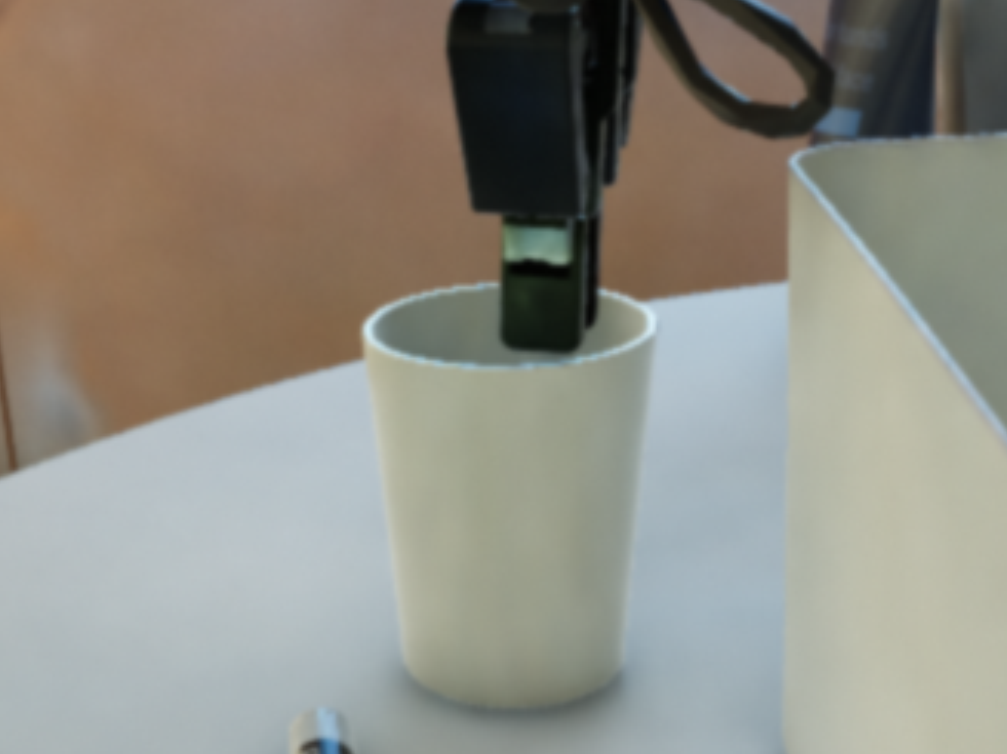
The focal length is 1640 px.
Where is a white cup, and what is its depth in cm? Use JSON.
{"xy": [543, 521], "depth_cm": 44.5}
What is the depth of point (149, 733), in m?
0.474
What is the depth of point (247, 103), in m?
1.679
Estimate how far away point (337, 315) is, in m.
1.763
